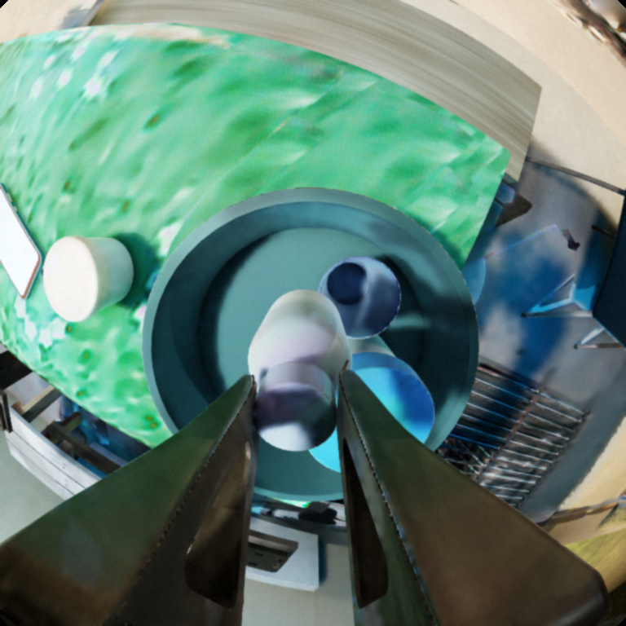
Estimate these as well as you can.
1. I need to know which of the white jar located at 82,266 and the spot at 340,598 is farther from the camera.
That's the spot at 340,598.
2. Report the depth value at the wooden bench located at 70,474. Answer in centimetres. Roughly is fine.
Approximately 60 centimetres.
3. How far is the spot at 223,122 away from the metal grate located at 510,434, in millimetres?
Just about 1399 millimetres.
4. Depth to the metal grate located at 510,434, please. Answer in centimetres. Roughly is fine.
Somewhere near 102 centimetres.
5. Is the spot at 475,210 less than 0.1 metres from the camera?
no
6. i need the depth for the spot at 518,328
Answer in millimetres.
The depth is 929 millimetres.
